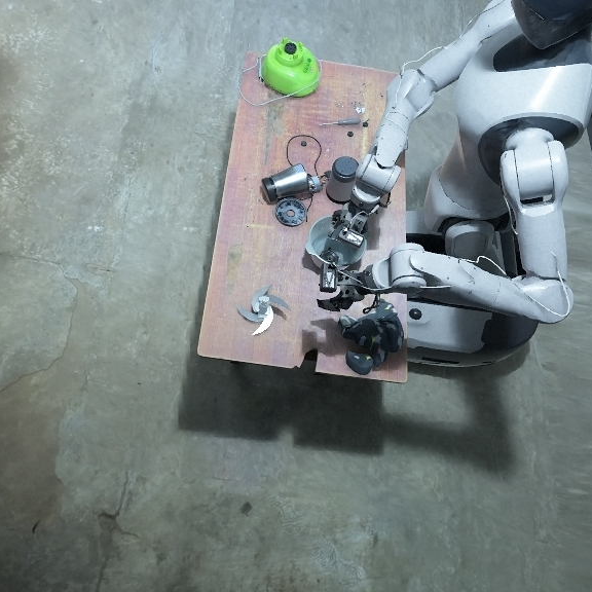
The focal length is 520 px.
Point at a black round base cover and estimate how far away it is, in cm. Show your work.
Position in the image: (283, 211)
Edge pixels: (275, 212), (307, 212)
Size in pixels = 307 - 275 = 32 px
True size ≈ 10.5 cm
Depth = focal length × true size / size in pixels = 520 × 10.5 / 32 = 170.6 cm
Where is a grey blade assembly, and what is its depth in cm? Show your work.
Position in the image: (262, 311)
Edge pixels: (254, 296), (271, 321)
Size in pixels = √((271 - 254)² + (321 - 296)²) = 30 px
True size ≈ 9.2 cm
Depth = focal length × true size / size in pixels = 520 × 9.2 / 30 = 159.5 cm
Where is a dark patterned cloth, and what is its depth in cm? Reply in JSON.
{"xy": [374, 333], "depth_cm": 147.0}
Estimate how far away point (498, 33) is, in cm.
123.8
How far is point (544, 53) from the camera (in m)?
1.094
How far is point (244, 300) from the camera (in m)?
1.581
